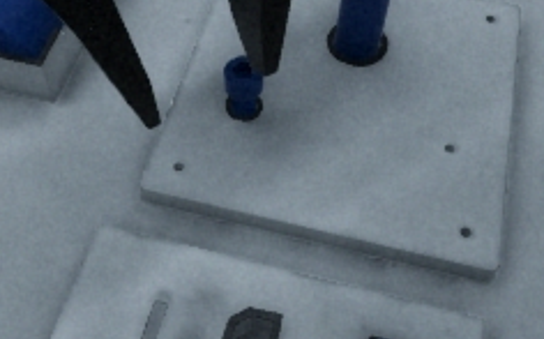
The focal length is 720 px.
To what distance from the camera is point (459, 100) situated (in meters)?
0.247

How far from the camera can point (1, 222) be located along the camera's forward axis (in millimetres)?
226

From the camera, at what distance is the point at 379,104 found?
0.245 metres

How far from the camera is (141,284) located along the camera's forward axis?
20.7cm

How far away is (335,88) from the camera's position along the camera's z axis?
0.814 feet

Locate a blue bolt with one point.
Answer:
(243, 102)

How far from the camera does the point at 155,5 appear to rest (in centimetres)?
27.9

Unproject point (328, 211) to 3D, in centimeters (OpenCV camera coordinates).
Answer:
(1.7, 1.3, 22.2)

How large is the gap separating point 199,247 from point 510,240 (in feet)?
0.317

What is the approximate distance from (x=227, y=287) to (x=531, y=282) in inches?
3.61

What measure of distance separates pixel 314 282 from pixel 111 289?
0.193ft

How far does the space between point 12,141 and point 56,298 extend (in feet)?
0.203

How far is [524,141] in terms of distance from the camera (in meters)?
0.250

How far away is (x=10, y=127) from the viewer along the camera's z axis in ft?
0.808

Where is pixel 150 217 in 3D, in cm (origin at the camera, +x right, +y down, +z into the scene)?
(-3.9, 1.6, 22.9)
